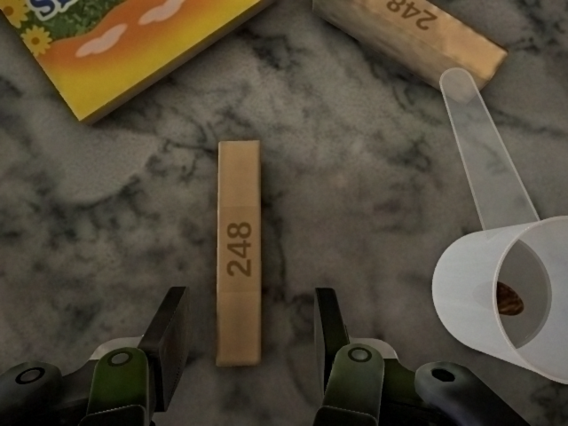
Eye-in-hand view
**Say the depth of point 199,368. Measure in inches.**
about 6.5 inches

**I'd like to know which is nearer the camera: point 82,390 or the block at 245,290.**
point 82,390

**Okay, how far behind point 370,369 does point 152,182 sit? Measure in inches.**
about 2.9 inches

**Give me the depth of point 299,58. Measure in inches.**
about 7.2 inches

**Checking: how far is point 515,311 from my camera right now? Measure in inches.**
about 6.3 inches

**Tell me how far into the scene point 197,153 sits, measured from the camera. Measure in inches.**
about 6.9 inches

